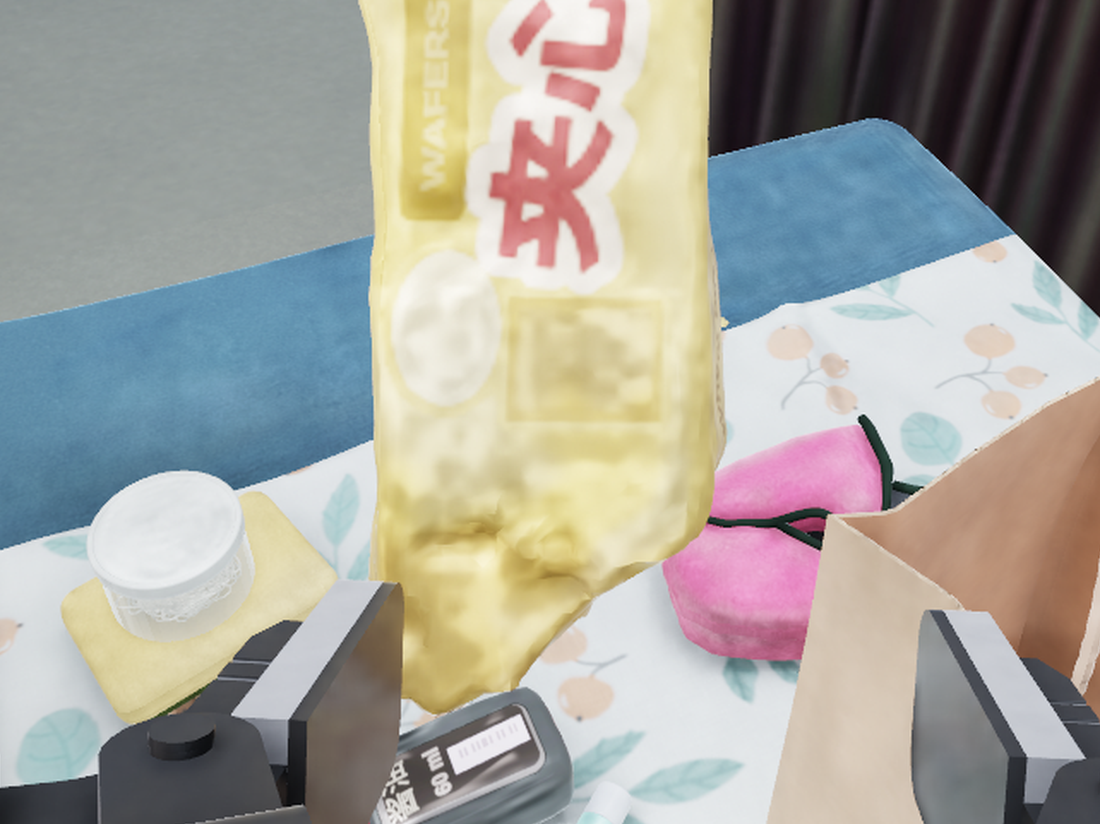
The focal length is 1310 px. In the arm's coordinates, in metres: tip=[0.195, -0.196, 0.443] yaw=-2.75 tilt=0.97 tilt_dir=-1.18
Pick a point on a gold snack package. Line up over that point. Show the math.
Gold snack package: pixel (586, 485)
Spot straight below the gripper: below the image
Error right in the image ≈ -0.011 m
Error up in the image ≈ 0.029 m
Image right, in the arm's axes = (cos(yaw), sin(yaw)) = (cos(-2.75), sin(-2.75)) = (-0.924, -0.382)
Image up, in the arm's axes = (-sin(yaw), cos(yaw)) = (0.382, -0.924)
Move = error right * image right + error up * image up = -0.011 * (-0.924, -0.382) + 0.029 * (0.382, -0.924) = (0.021, -0.023) m
Goal = tip + move = (0.195, -0.196) + (0.021, -0.023) = (0.216, -0.219) m
Distance to move = sqrt(0.021^2 + (-0.023)^2) = 0.031 m
Lined up to begin with (within 0.02 m)? 0.031 >= 0.02, so no
